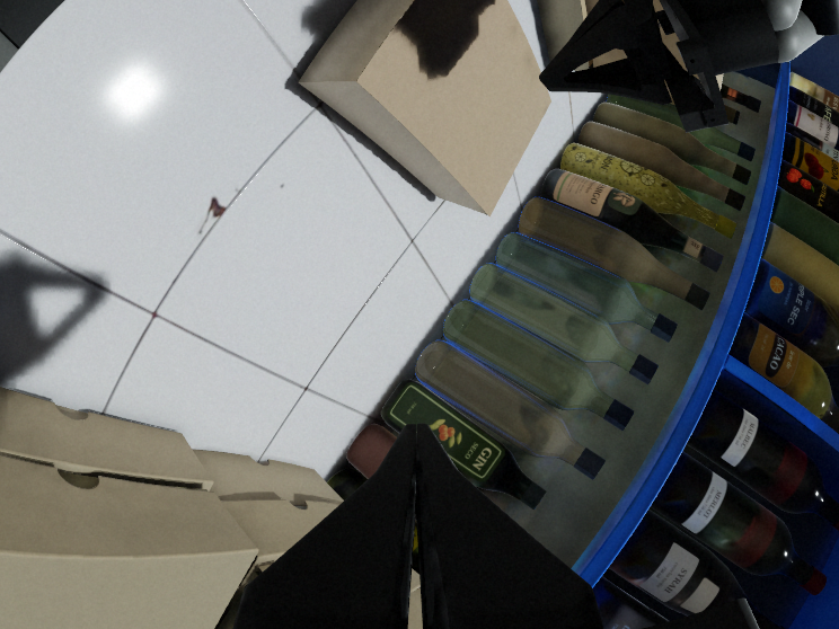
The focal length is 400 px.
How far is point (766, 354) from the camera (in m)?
0.36
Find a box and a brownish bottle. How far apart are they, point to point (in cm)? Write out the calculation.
Box: pixel (72, 565), depth ≈ 12.1 cm
Brownish bottle: pixel (520, 428), depth ≈ 49.0 cm
Offset across the image ≈ 29.0 cm
Depth offset = 49.0 − 12.1 = 36.9 cm
Distance = √(offset across the image² + depth offset²) = √(29.0² + 36.9²) = 46.9 cm
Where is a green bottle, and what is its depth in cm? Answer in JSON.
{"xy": [540, 377], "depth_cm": 49.7}
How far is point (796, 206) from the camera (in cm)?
37.6
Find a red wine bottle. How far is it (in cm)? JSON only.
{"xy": [731, 510], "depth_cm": 33.1}
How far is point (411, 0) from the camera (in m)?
0.18
